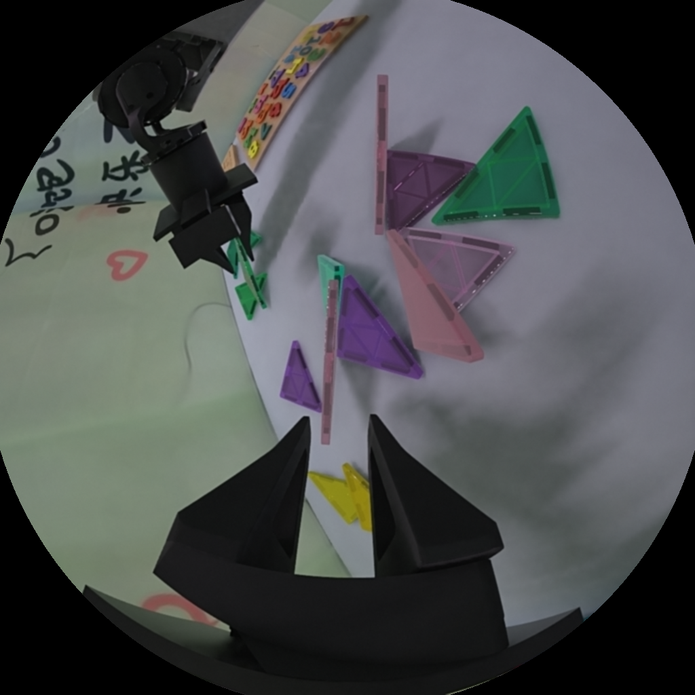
I'd like to know the distance between the wooden number puzzle board @ (276, 108) and the surface at (458, 448). I need it in metres. No need to be exact. Answer: 0.44 meters
Is distance camera to the wooden number puzzle board @ (276, 108) smaller than 0.1 meters? Return a boolean. Answer: False
How far does the camera sit from the purple triangle tile @ (303, 391)? I need it in metres. No need to be exact. Answer: 0.23 meters
Tell me which of the surface at (503, 535) and the surface at (281, 218) is more distant from the lens. Answer: The surface at (281, 218)
Measure how far the purple triangle tile @ (303, 391) and the surface at (281, 218) are from each other. I need it in metres. No need to be exact. Answer: 0.18 meters
The pink triangle tile @ (332, 299) closer than the surface at (305, 419)? Return a boolean. Answer: False
Camera distance of the surface at (248, 214)? I need it in metres. No need to be exact. Answer: 0.19 meters
